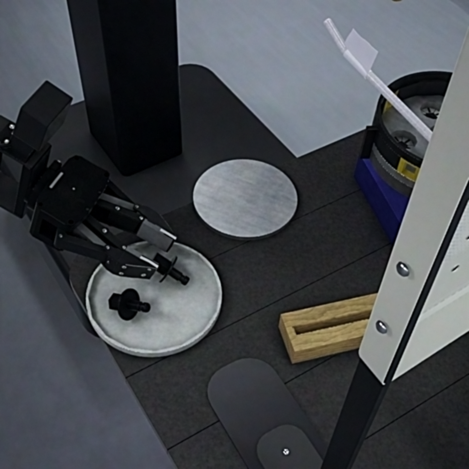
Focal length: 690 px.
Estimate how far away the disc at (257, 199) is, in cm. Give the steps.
True size ≈ 12.3 cm
Opposite edges: (193, 199), (297, 199)
Apparent size = 297 - 193 = 104 px
Distance = focal length × true size / apparent size = 690 × 12.3 / 104 = 81.6 cm
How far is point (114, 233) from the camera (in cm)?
137.9
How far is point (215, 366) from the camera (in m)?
0.681
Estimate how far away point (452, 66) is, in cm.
211.7
